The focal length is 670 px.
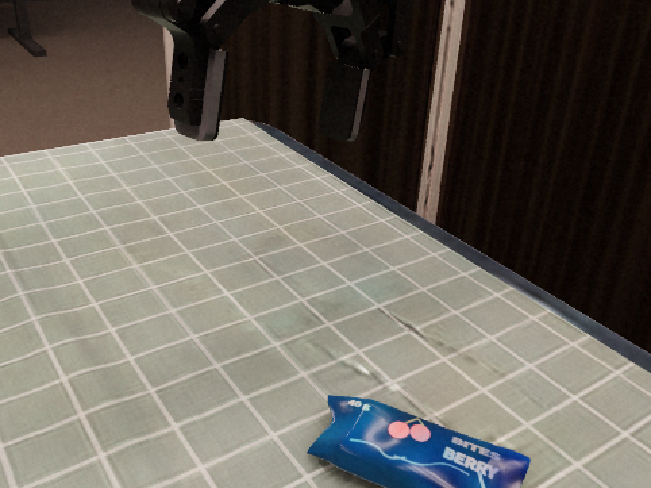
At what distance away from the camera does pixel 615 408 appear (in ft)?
1.459

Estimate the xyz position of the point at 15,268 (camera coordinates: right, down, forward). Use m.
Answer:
(-0.259, 0.020, 0.560)

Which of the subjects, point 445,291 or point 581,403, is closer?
point 581,403

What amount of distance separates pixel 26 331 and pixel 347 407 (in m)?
0.248

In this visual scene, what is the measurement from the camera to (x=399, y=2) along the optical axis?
1.096 feet

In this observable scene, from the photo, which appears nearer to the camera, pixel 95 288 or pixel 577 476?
pixel 577 476

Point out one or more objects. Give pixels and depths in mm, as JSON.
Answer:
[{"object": "blue snack packet", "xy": [489, 475], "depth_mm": 362}]

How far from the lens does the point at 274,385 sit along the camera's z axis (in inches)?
17.70

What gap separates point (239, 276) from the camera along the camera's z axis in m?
0.567

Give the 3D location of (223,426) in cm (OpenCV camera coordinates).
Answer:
(-6.3, 11.3, 41.5)

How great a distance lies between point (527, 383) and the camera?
463 mm

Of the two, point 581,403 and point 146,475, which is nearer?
point 146,475

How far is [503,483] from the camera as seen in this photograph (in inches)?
14.19

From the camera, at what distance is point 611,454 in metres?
0.409

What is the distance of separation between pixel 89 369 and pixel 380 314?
218mm

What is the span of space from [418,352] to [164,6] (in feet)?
1.055

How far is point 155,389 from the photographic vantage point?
44.2cm

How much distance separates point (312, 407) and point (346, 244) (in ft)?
0.719
